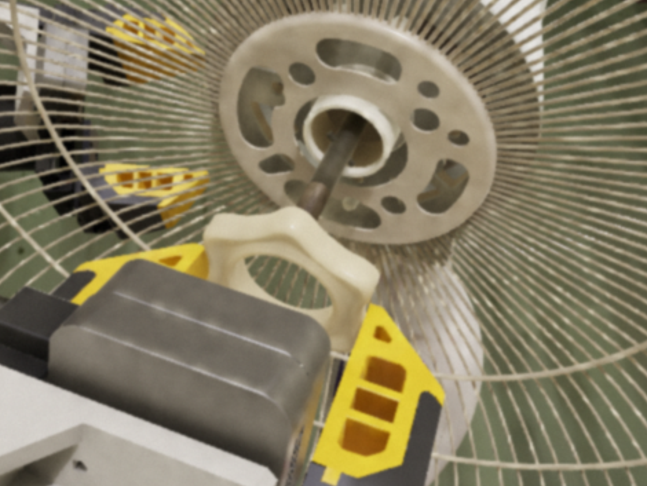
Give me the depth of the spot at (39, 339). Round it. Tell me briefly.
The depth is 0.15 m.
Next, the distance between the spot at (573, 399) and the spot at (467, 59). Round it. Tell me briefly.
About 1.03 m, straight-line.
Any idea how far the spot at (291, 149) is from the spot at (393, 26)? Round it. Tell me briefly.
It's about 0.07 m.
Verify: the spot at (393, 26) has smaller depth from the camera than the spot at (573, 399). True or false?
true
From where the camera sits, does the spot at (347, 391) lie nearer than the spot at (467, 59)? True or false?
true
